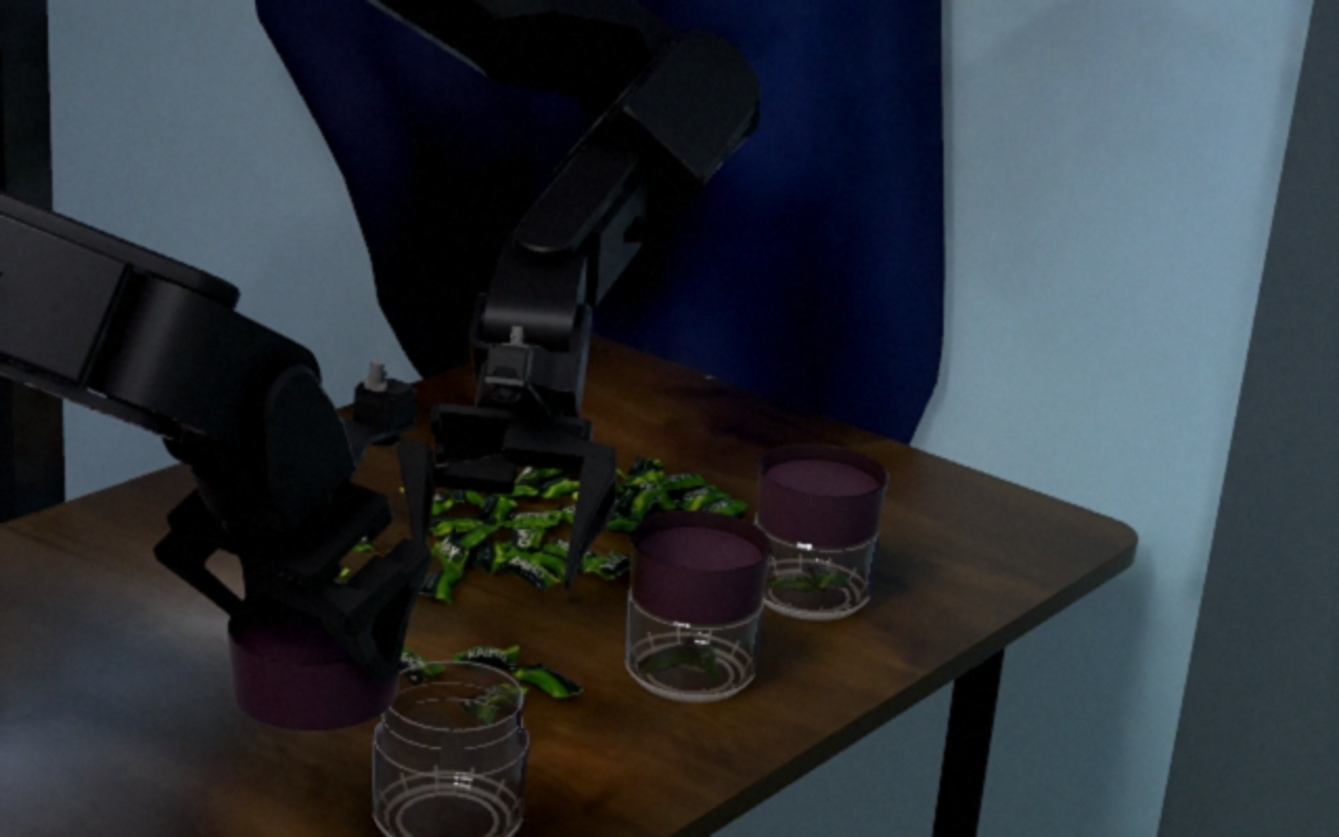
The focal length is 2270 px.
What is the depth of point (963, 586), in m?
1.698
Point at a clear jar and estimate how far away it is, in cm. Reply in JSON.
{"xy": [704, 655], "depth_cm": 148.4}
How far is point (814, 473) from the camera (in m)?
1.647
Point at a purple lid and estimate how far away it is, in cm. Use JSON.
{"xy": [714, 570], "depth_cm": 148.8}
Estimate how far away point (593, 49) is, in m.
1.713
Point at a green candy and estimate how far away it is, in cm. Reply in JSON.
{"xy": [545, 685], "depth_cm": 149.3}
